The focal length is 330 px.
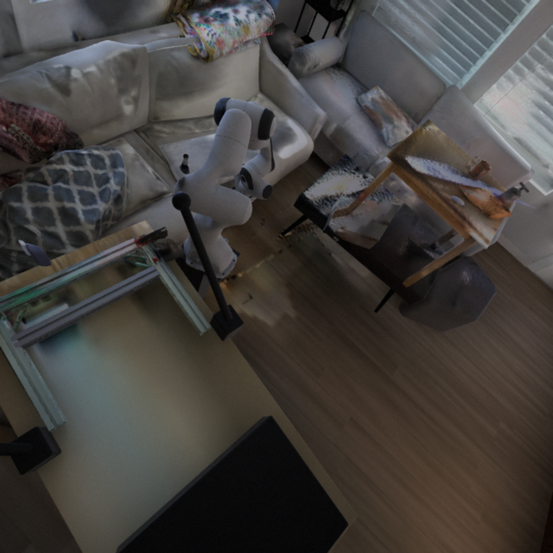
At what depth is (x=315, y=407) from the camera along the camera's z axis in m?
1.908

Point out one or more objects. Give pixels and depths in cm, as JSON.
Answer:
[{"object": "mug", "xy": [477, 173], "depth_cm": 160.6}, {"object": "floral patterned blanket", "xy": [235, 26], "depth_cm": 189.2}]

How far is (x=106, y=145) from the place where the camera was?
1.610 m

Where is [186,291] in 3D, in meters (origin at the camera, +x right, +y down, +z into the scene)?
(-0.311, 0.051, 1.144)

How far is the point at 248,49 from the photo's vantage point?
203.3cm

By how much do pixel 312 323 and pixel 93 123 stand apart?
1579 millimetres

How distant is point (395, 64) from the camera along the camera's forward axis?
2488mm

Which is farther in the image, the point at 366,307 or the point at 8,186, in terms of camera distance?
the point at 366,307

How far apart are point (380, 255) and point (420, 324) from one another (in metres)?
0.771

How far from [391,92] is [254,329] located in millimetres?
2104

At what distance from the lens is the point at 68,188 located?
135.0 cm

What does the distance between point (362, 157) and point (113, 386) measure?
2120mm

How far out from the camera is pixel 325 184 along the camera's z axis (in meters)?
2.058

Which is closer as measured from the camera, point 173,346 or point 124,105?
point 173,346

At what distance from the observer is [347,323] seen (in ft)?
7.231

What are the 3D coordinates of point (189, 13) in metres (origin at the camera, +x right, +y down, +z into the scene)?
(-0.486, -1.461, 1.843)

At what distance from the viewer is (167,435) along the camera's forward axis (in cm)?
95.1
